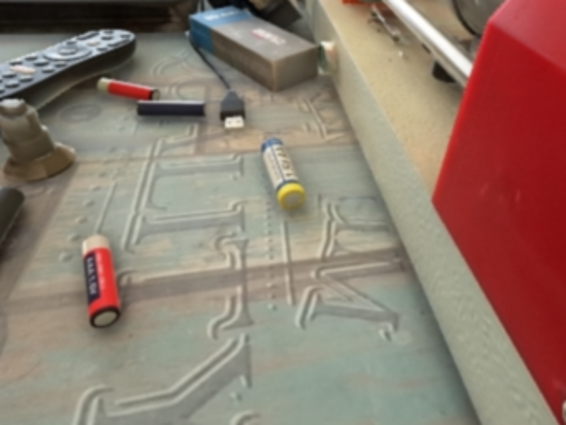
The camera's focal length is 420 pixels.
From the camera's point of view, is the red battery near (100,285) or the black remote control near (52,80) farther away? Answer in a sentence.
Comparing the black remote control near (52,80) with the red battery near (100,285), the object at greater depth is the black remote control.
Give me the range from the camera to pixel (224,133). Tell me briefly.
Measured from the camera, pixel (224,133) is 28.8 centimeters away.
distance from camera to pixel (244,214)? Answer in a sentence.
In this image, the depth of pixel (244,214) is roughly 23.6 centimeters.
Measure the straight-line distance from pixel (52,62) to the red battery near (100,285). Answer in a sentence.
The straight-line distance between pixel (52,62) and the red battery near (100,285) is 19.8 centimeters.
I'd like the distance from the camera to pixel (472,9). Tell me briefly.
The distance between the lens and pixel (472,9) is 19.4 centimeters.
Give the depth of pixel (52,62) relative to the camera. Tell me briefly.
Pixel (52,62) has a depth from the camera of 31.4 centimeters.
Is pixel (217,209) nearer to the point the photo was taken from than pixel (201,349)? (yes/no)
no
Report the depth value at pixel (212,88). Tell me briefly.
The z-distance from the camera to pixel (212,88) is 33.1 centimeters.
